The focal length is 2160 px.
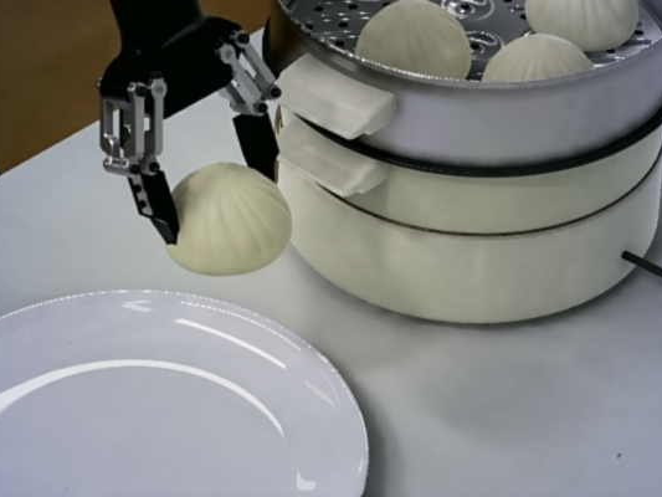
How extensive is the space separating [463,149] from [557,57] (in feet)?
0.295

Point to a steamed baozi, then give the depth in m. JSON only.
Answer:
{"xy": [224, 205], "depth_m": 1.258}

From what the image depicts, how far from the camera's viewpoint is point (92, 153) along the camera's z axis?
1.650 metres

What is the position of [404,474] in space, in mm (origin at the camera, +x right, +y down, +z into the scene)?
(47, 145, 1389)

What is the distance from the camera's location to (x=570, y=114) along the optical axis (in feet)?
4.546

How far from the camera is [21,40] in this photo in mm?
3093

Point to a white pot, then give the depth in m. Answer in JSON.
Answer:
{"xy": [562, 185], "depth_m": 1.425}

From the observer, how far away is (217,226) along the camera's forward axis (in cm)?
125.6

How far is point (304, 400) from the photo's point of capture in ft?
4.661

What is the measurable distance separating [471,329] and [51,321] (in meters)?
0.288

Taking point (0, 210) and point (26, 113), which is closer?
point (0, 210)

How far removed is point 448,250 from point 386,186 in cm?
6.2

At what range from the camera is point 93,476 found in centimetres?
137.6

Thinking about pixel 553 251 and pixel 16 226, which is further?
pixel 16 226

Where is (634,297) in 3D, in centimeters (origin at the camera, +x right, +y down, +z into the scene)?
(21.3, 3.5, 152.5)

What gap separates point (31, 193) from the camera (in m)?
1.612

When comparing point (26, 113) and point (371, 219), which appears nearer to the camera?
point (371, 219)

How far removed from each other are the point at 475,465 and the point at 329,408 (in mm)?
101

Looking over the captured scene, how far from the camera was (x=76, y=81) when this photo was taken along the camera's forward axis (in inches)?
118.71
